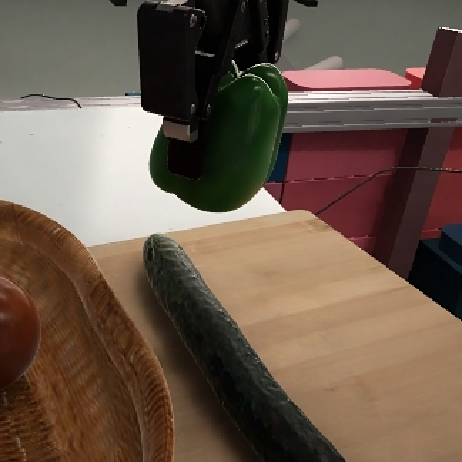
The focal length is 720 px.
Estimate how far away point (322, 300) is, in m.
0.554
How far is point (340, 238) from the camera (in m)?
0.645
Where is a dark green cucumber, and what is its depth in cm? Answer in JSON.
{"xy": [166, 270], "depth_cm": 51.7}
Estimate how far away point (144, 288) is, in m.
0.554
